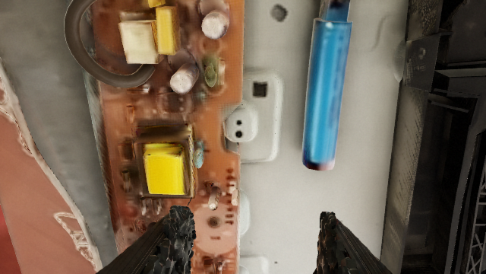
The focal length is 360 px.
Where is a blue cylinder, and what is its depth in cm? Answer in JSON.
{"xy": [329, 79], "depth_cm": 16.9}
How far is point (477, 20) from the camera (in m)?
0.155
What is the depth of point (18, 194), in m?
0.230
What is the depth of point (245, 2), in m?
0.176
